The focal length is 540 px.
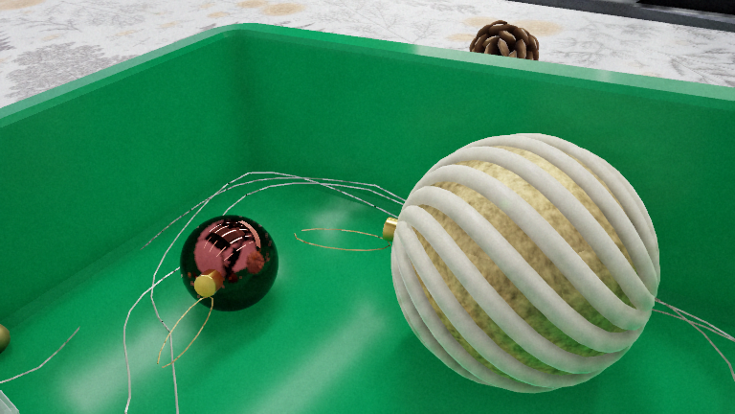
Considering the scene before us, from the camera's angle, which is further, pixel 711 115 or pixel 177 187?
pixel 177 187

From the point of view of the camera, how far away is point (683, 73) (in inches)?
12.34

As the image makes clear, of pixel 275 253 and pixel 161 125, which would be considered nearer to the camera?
pixel 275 253

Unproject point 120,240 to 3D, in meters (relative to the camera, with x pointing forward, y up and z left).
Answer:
(0.201, -0.012, 0.092)

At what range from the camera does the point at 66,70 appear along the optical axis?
0.379m

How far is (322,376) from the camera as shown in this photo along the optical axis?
0.148m

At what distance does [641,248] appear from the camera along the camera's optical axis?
0.111m

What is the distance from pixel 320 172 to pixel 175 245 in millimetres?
64

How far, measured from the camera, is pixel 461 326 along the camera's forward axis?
0.371 ft

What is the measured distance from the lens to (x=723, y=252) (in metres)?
0.147

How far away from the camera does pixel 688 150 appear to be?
0.466ft

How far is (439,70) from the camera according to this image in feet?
0.573

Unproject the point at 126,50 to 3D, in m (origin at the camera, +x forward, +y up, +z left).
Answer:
(0.408, 0.118, 0.182)

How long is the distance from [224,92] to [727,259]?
7.33 inches

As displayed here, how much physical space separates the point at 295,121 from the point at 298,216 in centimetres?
4.0

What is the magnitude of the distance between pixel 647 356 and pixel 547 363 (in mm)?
51

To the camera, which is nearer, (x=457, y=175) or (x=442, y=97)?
(x=457, y=175)
